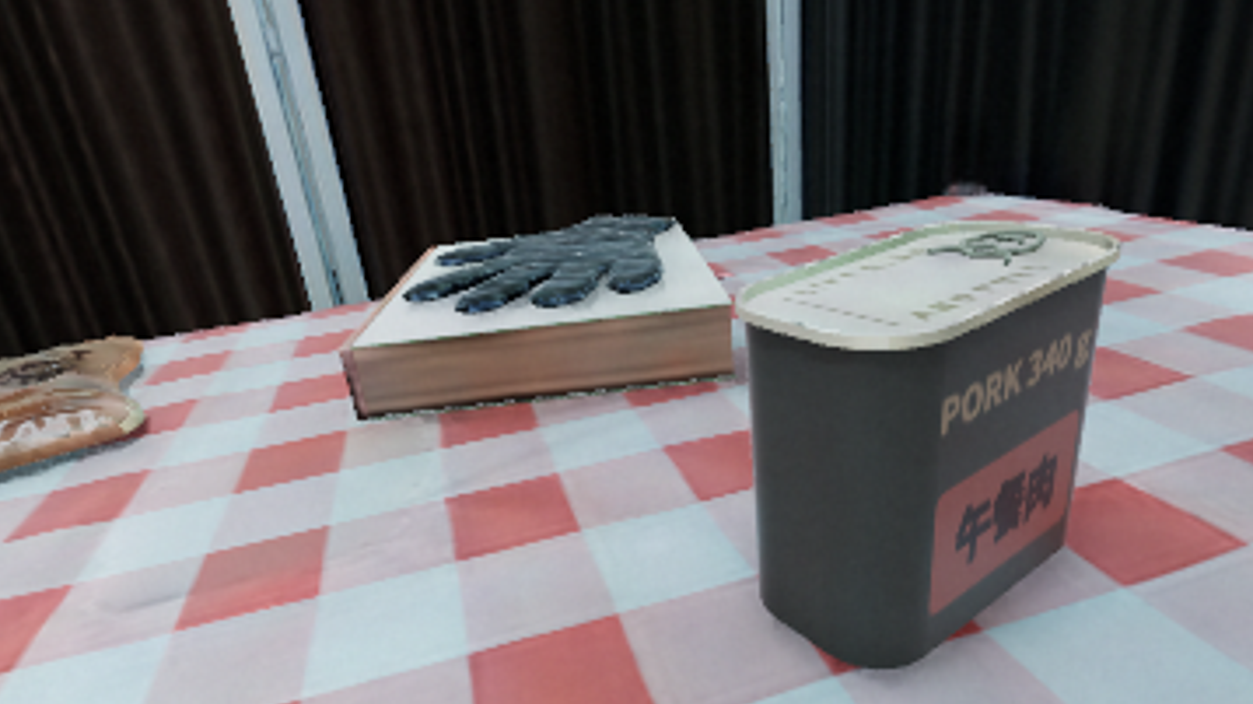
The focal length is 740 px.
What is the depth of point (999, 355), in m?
0.153
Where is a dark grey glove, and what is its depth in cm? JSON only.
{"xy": [558, 257], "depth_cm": 39.8}
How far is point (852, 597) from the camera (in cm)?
16.3
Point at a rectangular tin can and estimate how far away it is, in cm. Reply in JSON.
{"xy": [957, 499], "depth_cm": 15.9}
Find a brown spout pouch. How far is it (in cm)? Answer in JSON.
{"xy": [96, 411], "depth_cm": 34.0}
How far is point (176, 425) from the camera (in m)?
0.359
